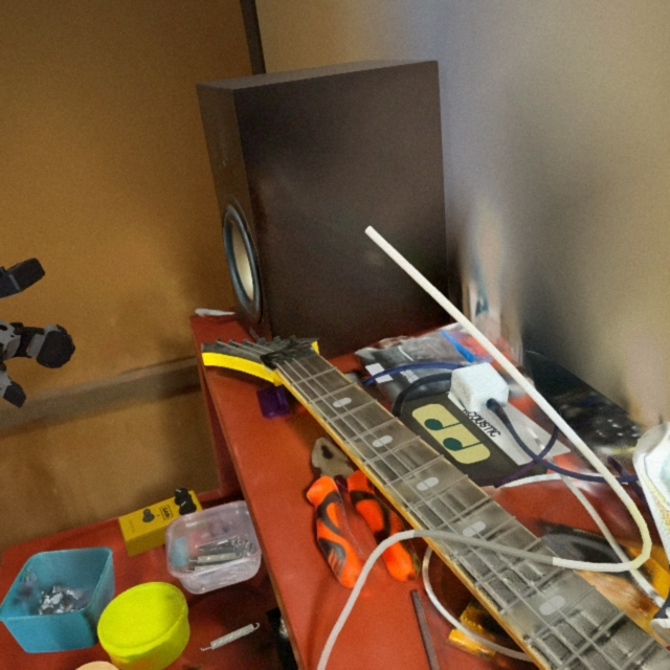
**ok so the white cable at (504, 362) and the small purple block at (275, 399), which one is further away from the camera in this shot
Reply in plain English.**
The small purple block is further.

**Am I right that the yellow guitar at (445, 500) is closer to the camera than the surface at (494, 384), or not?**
Yes

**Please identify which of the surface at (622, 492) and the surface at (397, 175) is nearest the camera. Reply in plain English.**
The surface at (622, 492), by the look of it.

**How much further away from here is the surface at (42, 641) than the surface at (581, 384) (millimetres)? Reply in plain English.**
Around 183 mm deeper.

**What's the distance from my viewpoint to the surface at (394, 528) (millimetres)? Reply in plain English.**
It's 464 mm away.

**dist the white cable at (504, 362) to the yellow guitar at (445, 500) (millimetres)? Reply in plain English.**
Looks like 116 mm.

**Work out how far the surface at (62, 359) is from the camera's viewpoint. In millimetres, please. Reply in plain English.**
955 mm from the camera.

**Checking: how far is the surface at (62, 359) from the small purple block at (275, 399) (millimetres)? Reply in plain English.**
About 433 mm apart.

